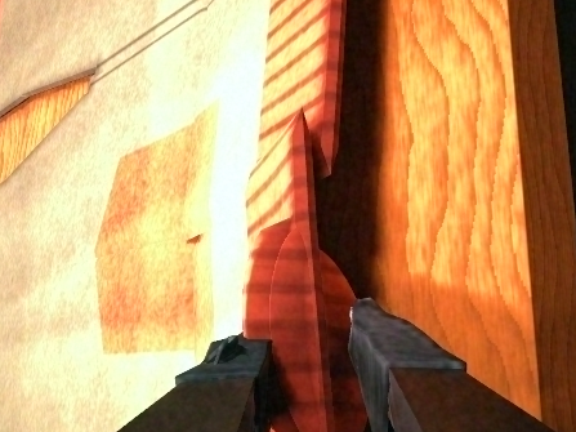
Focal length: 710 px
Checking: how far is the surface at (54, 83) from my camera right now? 325 millimetres
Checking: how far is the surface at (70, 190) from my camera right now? 287 millimetres
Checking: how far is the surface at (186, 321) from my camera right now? 207 millimetres
